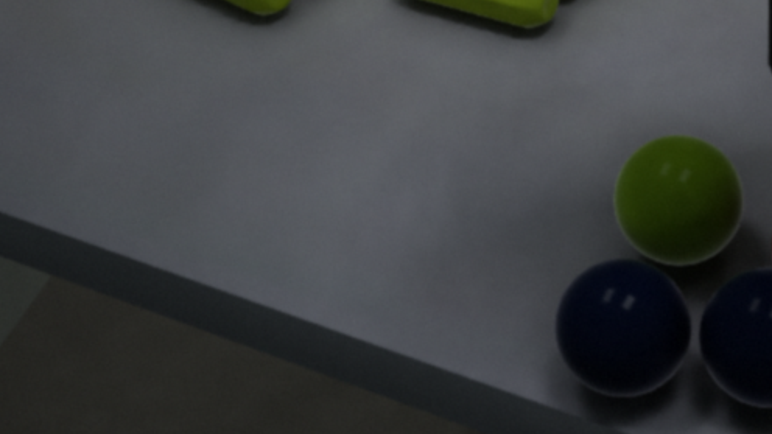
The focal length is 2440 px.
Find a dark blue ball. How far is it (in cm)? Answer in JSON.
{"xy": [763, 336], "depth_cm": 57.7}
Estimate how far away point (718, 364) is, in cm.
58.4
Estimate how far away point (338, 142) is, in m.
0.696
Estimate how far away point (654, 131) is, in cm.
68.4
